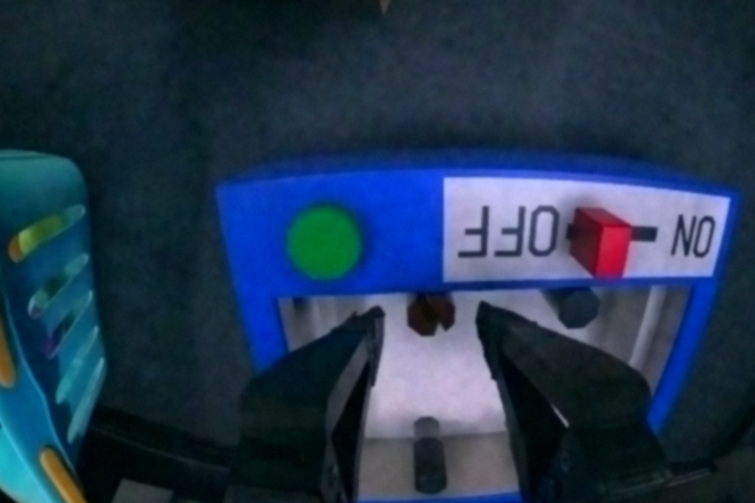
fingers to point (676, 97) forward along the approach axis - 71mm
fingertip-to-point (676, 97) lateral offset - right 146mm
